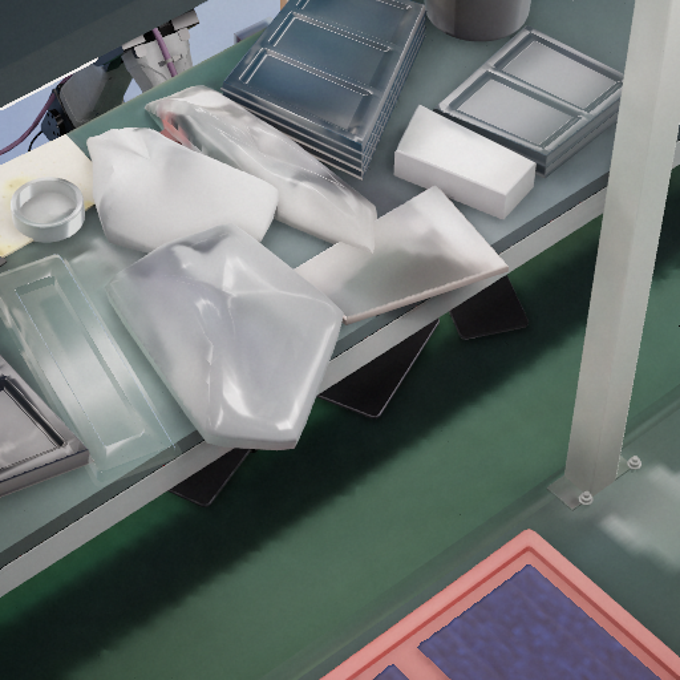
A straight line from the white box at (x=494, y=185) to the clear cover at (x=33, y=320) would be 0.44 meters long.
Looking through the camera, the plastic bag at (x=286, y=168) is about 2.01 meters away.
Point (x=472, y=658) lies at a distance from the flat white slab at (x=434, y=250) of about 0.47 meters.
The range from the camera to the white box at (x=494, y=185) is 1.99 meters.
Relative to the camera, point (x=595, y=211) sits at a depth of 2.08 meters.
